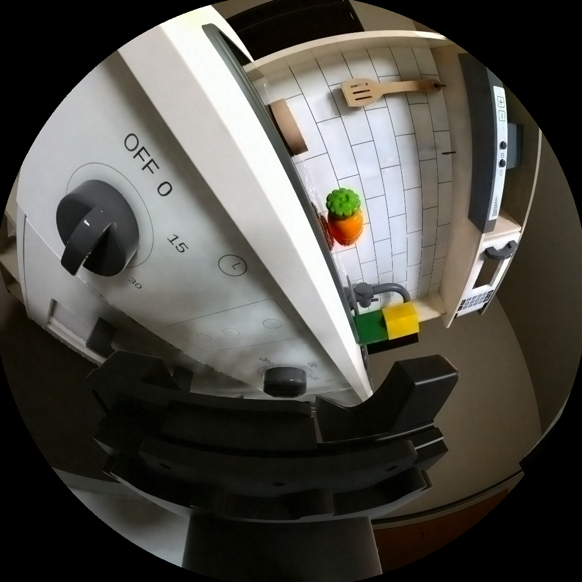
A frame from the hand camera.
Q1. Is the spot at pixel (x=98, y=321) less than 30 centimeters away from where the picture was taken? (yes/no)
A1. yes

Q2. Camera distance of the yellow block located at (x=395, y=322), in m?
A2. about 0.218 meters

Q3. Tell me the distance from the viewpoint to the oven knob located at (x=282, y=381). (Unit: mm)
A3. about 155 millimeters

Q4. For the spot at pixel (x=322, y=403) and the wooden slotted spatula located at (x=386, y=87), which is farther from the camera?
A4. the wooden slotted spatula located at (x=386, y=87)

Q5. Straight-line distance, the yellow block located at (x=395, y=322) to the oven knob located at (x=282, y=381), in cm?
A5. about 14.9 centimeters

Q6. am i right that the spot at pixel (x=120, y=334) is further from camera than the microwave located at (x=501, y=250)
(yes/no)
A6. no

